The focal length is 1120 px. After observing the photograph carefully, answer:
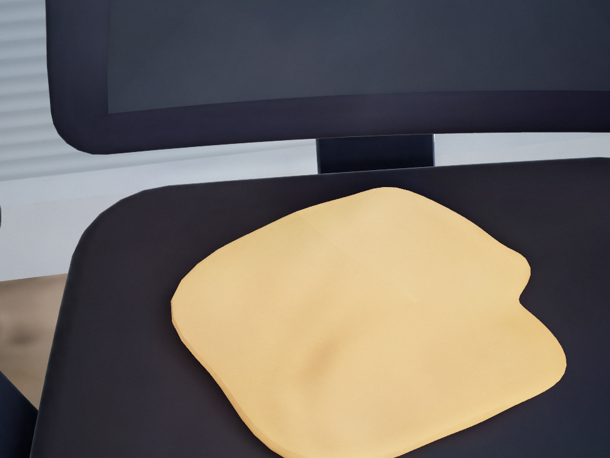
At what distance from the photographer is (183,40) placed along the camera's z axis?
2.497ft

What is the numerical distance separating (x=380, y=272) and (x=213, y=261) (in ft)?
0.359

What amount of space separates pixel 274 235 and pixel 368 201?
73 mm

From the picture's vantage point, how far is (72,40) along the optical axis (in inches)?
28.92

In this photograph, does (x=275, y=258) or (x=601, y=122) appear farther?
(x=601, y=122)

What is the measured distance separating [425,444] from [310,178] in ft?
0.801

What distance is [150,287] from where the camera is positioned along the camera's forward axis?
75.0cm

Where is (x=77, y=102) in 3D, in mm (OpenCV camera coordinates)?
(-155, -86, 762)

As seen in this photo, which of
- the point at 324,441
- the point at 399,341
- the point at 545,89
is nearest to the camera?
the point at 324,441

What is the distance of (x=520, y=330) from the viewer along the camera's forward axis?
711 millimetres

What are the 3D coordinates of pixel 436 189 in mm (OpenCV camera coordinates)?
(95, -29, 811)

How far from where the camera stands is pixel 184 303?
2.333 feet

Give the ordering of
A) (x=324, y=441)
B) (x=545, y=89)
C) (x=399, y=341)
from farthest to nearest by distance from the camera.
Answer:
(x=545, y=89), (x=399, y=341), (x=324, y=441)

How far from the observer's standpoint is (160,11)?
74.5 cm

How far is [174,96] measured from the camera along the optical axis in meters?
0.781

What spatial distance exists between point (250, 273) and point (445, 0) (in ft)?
0.750

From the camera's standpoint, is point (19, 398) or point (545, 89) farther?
point (545, 89)

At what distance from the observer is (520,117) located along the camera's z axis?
795mm

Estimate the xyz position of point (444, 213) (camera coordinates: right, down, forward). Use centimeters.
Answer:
(9.7, -1.1, 77.7)

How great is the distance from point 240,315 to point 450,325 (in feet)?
0.435

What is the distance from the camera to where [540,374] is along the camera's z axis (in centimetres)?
68.6

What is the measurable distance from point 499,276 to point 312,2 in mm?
225

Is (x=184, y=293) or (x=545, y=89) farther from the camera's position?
(x=545, y=89)
